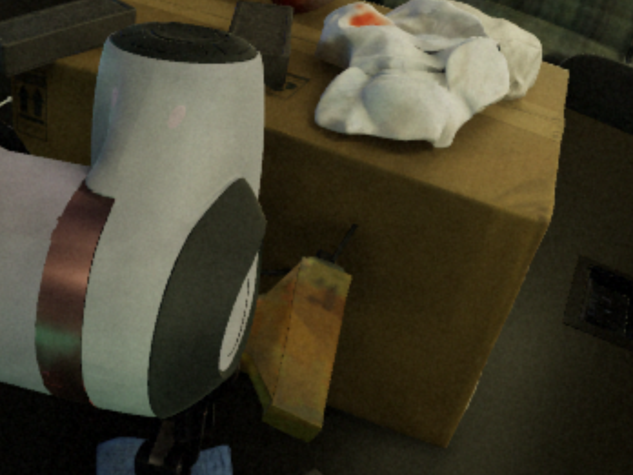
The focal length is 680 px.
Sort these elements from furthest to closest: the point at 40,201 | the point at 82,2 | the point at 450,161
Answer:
the point at 82,2, the point at 450,161, the point at 40,201

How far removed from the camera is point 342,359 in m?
0.580

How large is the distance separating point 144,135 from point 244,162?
6.0 centimetres

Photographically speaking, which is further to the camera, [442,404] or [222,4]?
[222,4]

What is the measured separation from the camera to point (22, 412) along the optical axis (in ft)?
1.852

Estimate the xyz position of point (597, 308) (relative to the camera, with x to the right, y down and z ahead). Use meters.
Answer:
(0.352, 0.090, 0.807)

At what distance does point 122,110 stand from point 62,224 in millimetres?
55

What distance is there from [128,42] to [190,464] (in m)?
0.286

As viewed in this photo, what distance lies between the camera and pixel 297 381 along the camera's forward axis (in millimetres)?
381

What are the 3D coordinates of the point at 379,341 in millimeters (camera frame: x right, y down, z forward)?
(50, 84, 552)

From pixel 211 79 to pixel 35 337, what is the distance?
4.81 inches

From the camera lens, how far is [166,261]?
0.781 ft

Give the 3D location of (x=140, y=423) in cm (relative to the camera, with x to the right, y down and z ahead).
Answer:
(-15.9, 15.9, 57.9)

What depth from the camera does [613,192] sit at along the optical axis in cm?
105.7

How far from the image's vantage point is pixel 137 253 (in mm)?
236

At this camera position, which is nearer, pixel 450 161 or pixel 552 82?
pixel 450 161

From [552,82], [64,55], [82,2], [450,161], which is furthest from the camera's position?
[552,82]

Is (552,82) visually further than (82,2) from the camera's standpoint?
Yes

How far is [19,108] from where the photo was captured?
56.6 centimetres

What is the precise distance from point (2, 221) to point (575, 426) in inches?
23.04

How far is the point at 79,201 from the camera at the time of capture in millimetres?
246

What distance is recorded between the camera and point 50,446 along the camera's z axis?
54.2 centimetres

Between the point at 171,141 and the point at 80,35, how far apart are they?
0.329 metres
